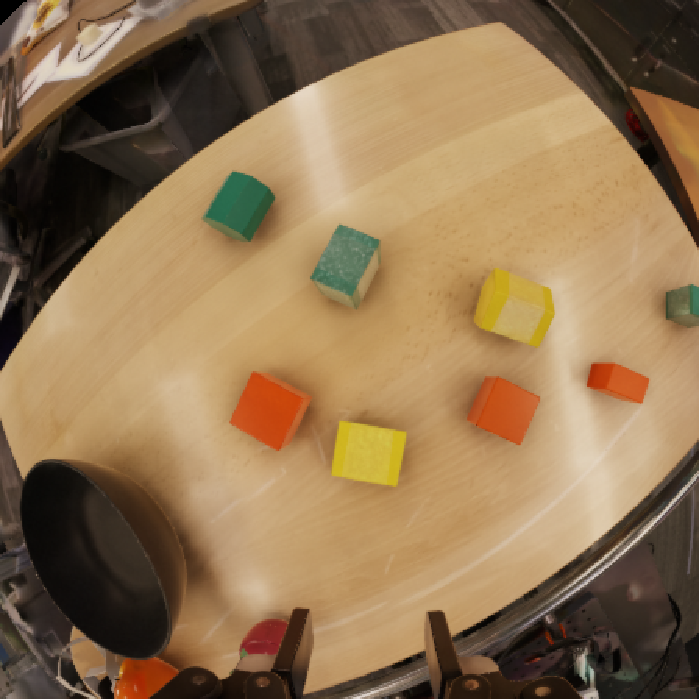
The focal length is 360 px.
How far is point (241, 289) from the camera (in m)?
0.232
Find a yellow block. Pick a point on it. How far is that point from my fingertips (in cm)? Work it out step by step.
Where the fingertips would meet: pixel (369, 623), depth ≈ 12.1 cm
Yellow block: pixel (370, 450), depth ≈ 19.7 cm
Forward = object depth - fingertip depth = 19.7 - 12.1 = 7.6 cm
Right of the fingertips ≈ 0.0 cm
Down from the fingertips ≈ -5.9 cm
Straight-line distance = √(forward² + right² + down²) = √(7.6² + 0.0² + (-5.9)²) = 9.6 cm
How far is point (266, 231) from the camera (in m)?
0.231
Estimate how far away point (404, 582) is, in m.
0.231
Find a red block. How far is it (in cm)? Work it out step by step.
Position in the image: (266, 404)
Edges: (255, 438), (283, 382)
Span in the image = √((283 - 255)² + (438 - 382)²) = 63 px
Actual span ≈ 3.9 cm
Distance from the camera = focal length · actual span / span in the image = 360 · 3.9 / 63 = 22.3 cm
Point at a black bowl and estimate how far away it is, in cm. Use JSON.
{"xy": [108, 523], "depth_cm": 23.4}
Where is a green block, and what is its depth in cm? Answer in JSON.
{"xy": [230, 214], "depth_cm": 19.5}
